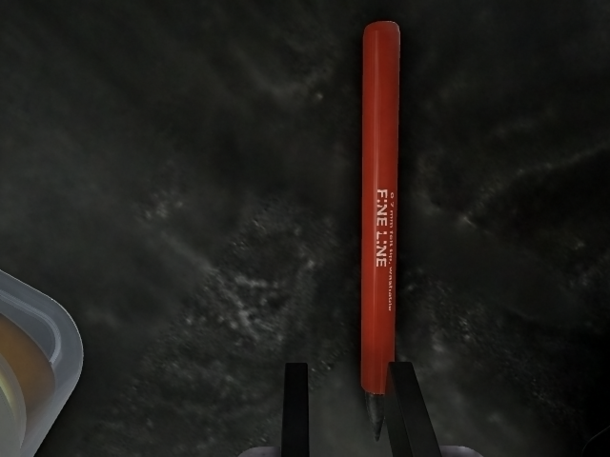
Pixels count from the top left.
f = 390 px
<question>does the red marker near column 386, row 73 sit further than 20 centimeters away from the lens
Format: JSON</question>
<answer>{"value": false}</answer>
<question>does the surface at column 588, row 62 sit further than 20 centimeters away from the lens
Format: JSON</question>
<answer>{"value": false}</answer>
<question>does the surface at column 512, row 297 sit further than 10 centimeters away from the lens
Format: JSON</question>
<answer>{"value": true}</answer>
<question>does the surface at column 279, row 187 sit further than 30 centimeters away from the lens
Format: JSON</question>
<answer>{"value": false}</answer>
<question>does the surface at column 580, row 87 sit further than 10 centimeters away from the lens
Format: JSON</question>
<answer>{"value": true}</answer>
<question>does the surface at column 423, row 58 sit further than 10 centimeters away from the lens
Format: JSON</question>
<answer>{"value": true}</answer>
